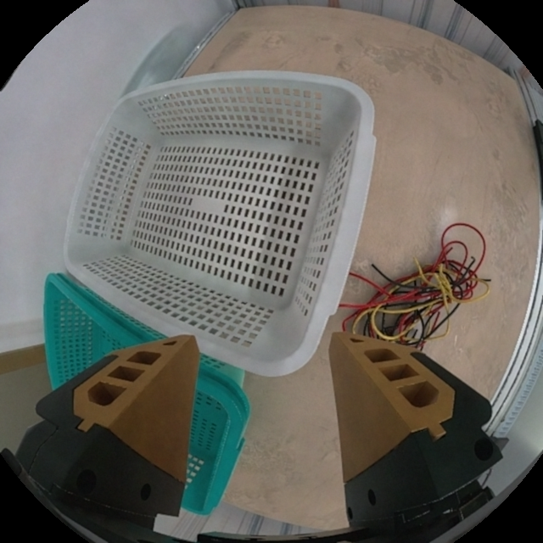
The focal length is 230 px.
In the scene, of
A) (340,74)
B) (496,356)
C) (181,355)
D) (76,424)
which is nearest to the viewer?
(76,424)

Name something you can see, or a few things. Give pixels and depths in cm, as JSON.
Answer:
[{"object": "green basket", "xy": [224, 448], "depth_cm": 15.3}, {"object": "white basket", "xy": [345, 121], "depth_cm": 17.4}]

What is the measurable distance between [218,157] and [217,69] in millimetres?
217

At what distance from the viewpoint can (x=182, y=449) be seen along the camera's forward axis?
0.062m

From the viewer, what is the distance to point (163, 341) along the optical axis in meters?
0.079

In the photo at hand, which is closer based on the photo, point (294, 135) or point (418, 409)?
point (418, 409)

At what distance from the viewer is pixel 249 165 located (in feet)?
0.870

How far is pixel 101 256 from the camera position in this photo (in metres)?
0.264

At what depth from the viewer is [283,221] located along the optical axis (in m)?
0.264

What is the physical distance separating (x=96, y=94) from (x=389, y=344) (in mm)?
538

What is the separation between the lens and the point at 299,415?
0.259 meters

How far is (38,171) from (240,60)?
40.6 cm

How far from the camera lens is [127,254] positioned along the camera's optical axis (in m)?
0.301

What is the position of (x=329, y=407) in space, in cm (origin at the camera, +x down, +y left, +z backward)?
(17.8, -7.6, -25.1)

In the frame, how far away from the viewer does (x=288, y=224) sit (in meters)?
0.255

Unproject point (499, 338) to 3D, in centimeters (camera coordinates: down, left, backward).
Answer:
(9.7, -33.0, -19.6)

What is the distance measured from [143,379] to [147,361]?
23mm

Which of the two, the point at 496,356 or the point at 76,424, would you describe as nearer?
the point at 76,424
